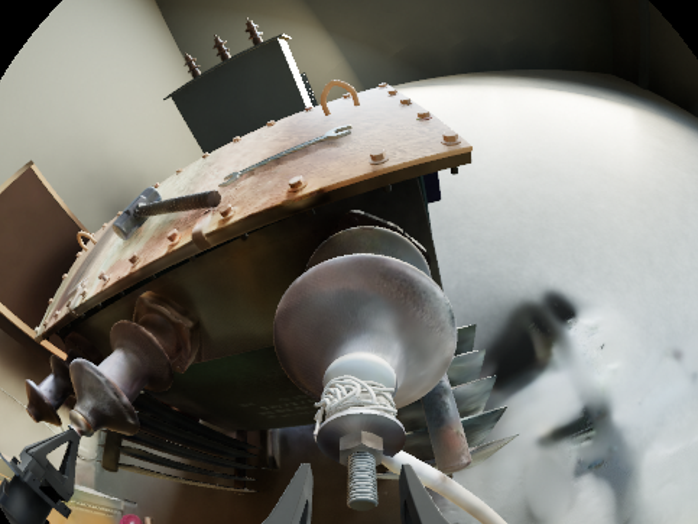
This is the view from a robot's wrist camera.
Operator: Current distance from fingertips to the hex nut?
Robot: 12 millimeters.
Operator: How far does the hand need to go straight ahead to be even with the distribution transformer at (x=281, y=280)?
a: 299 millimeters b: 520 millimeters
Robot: a
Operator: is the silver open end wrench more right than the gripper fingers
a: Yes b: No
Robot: b
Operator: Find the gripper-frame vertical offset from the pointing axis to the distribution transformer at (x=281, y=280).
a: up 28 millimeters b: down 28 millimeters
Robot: b
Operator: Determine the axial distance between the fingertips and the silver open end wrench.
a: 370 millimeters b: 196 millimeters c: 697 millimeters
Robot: a
